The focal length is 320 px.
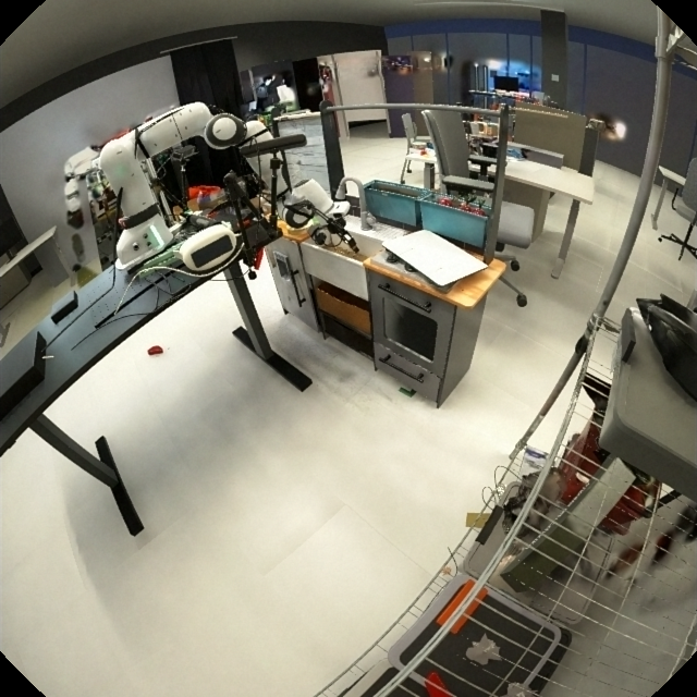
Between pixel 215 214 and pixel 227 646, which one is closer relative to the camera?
pixel 227 646

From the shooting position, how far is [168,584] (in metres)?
0.826

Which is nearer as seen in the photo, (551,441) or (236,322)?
(551,441)

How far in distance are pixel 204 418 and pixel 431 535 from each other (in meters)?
1.090

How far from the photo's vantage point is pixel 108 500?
1.062 m

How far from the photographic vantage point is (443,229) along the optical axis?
3.264 feet

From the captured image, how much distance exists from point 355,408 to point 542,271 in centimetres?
161.2

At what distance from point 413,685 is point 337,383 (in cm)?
118.5

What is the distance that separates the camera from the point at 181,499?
1.079 metres

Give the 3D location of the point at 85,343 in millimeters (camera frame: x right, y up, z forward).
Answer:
(-744, 14, 685)

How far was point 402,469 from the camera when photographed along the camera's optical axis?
43.55 inches

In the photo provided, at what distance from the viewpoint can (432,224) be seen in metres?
1.014

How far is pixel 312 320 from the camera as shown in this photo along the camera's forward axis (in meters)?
1.549

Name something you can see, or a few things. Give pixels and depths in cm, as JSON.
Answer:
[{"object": "oven door", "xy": [398, 313], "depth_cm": 109.8}, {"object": "teal planter box", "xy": [400, 197], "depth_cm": 102.3}, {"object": "white panel", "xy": [448, 270], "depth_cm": 87.3}, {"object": "white electronic gadget", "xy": [214, 245], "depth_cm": 78.8}, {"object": "dark grey panel", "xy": [432, 388], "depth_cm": 119.5}]

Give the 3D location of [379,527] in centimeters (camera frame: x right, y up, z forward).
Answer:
(10.6, -61.2, 96.6)

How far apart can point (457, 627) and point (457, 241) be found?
1.134m

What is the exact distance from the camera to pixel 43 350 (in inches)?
25.73

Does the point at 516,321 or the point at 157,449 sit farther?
the point at 516,321
